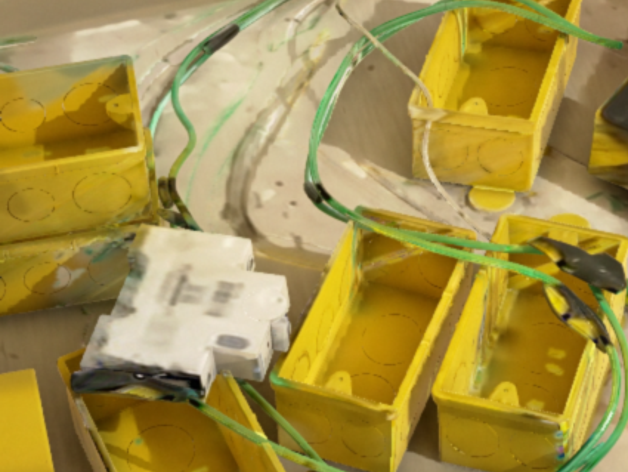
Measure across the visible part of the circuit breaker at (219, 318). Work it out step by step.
Physical size ≈ 7.2 cm
Endpoints: (119, 293), (289, 336)
Size in pixels = √((289 - 119)² + (336 - 293)²) = 175 px
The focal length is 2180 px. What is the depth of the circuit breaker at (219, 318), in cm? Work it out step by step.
Depth = focal length · physical size / size in pixels = 2180 · 7.2 / 175 = 89.7 cm
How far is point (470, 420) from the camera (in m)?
0.87
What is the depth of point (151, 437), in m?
0.91
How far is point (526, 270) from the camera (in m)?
0.90
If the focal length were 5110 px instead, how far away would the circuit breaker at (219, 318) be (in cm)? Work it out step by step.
Depth = focal length · physical size / size in pixels = 5110 · 7.2 / 175 = 210.2 cm
